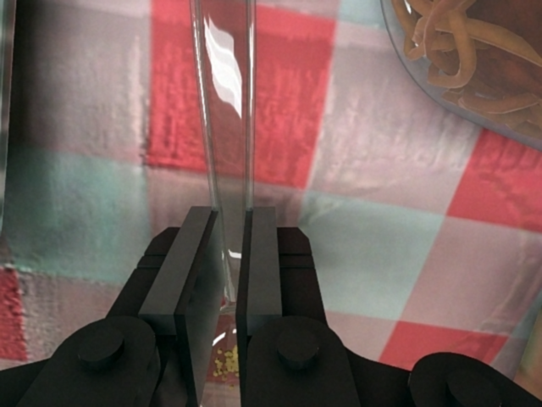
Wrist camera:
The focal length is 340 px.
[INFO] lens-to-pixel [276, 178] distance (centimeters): 9.2
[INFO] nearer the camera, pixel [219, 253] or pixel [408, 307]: pixel [219, 253]
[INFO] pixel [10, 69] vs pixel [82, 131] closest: pixel [10, 69]
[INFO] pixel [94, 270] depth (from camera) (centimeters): 10.5
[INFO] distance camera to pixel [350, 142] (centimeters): 8.8
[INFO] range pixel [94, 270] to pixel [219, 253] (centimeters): 5.0
